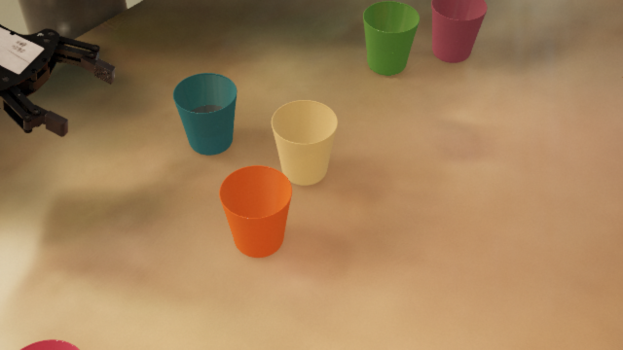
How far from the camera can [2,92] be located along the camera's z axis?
650 mm

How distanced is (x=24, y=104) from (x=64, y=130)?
0.132 feet

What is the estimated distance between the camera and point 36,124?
655 mm

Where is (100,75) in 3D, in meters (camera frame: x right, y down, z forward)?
(-0.201, -0.095, 0.706)

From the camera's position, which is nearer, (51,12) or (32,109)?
(32,109)

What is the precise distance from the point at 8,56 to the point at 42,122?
2.77 inches

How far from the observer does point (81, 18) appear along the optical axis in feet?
3.85

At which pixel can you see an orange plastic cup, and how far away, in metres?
(249, 220), 0.779 metres

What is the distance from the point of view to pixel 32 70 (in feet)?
2.19

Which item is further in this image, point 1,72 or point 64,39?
point 64,39

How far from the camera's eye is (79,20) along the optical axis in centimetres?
117.4

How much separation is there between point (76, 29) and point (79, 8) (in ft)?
0.13

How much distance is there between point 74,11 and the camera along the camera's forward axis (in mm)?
1159

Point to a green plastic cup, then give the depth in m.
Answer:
[393, 47], 1.032 m

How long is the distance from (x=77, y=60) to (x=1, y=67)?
0.236 ft

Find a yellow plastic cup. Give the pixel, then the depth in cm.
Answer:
(296, 141), 94.7 cm

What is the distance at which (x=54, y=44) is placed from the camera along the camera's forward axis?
69.3 cm

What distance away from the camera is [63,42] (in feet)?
2.31

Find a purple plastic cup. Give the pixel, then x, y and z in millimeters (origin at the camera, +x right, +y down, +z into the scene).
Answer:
(454, 15), at (214, -240, 1111)

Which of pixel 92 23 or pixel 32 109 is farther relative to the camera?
pixel 92 23

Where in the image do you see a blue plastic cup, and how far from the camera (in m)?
(206, 98), 0.970 m

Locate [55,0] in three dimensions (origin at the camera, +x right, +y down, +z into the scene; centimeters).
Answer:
(-39.3, -26.9, 114.1)
